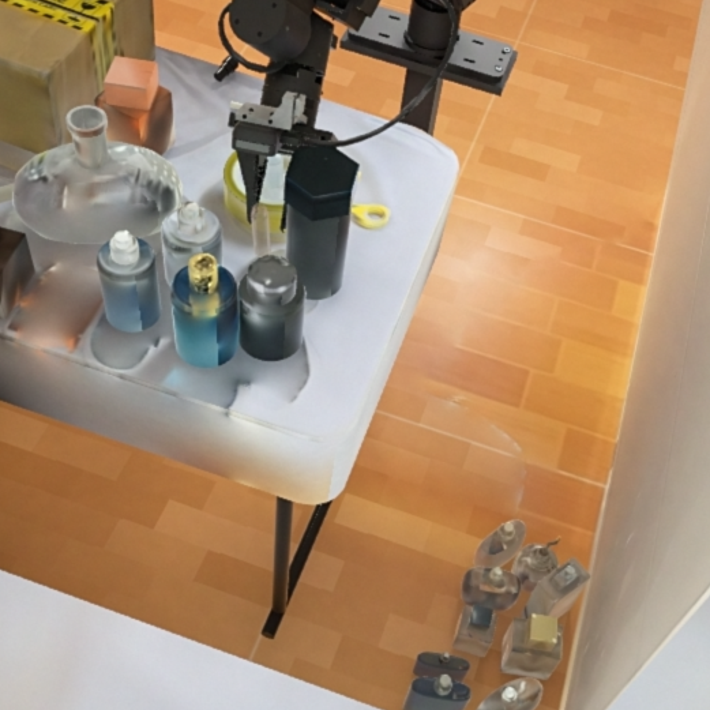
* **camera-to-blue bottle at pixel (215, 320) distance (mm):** 905
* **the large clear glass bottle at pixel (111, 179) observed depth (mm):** 982
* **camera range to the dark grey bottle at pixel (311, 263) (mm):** 974
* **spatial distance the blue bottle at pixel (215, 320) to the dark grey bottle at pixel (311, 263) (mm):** 122
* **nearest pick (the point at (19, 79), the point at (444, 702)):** point at (19, 79)
